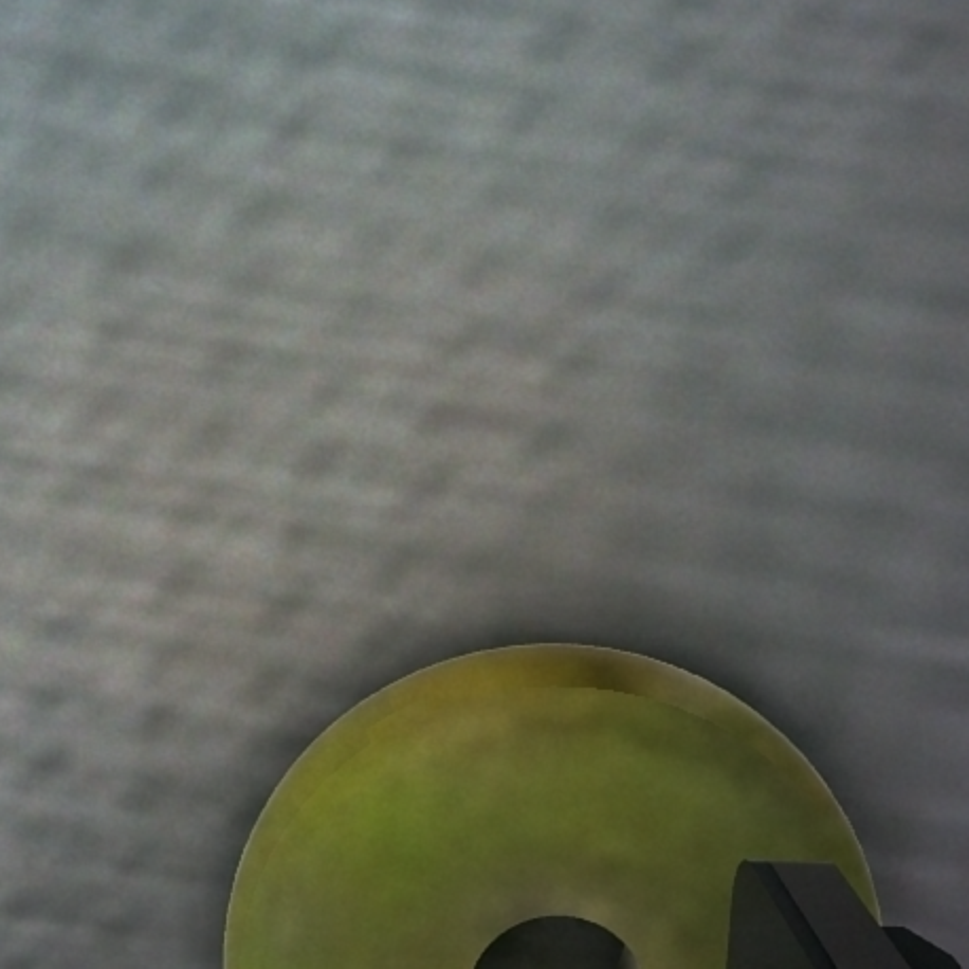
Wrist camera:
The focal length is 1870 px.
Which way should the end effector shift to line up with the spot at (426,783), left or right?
Right, judging by the image.
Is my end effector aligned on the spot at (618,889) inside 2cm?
Nope
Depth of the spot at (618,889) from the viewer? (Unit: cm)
Approximately 18.6cm.
